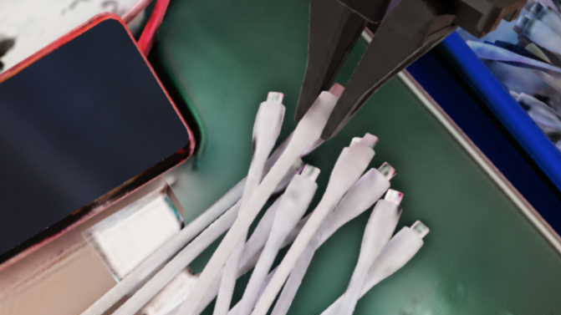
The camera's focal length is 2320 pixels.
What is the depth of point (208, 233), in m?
1.07
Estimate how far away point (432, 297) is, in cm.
107.6
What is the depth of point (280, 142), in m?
1.10
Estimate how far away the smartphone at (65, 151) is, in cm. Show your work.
Actual size ≈ 8.0 cm
Opposite edges: (14, 65), (101, 211)
Size in the image = sqrt((101 - 14)^2 + (211 - 65)^2) = 170 px
Depth = focal length * actual size / size in the image = 2320 * 8.0 / 170 = 109.2 cm
